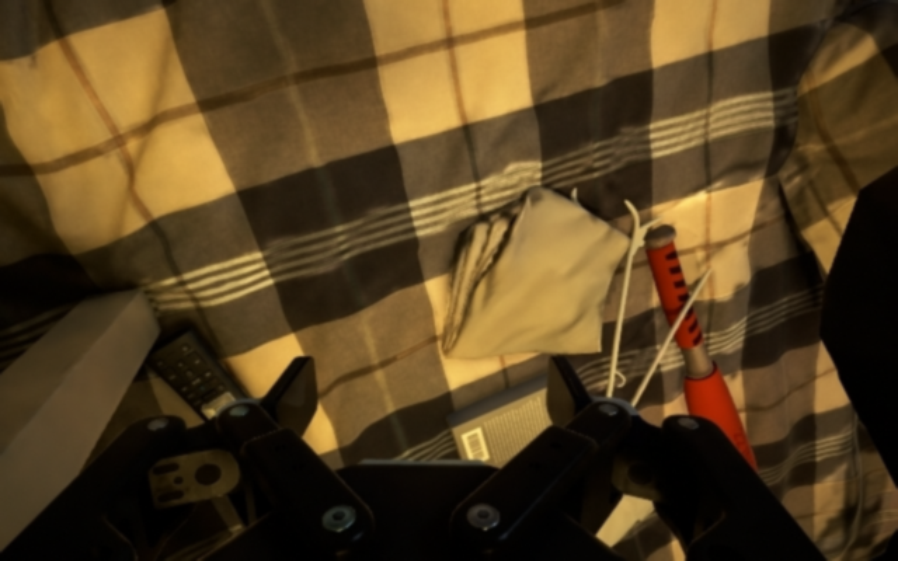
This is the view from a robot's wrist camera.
Project the fingertip-to-pixel (568, 65) vector onto the approach axis: how long is it, in inches? 13.8 inches.
Project the fingertip-to-folded cloth at pixel (543, 292) vector onto the approach axis: how long is it, in inches? 14.0 inches.
Project the fingertip-to-pixel (24, 31) vector onto the approach axis: how long is it, in inches? 8.2 inches.
